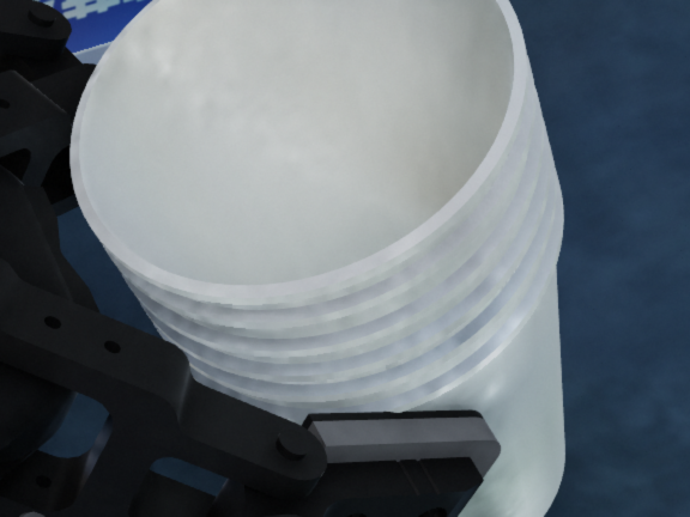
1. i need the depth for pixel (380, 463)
257 mm or so.
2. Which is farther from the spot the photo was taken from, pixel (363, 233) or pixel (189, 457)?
It's pixel (363, 233).
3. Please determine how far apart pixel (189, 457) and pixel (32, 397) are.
roughly 24 mm
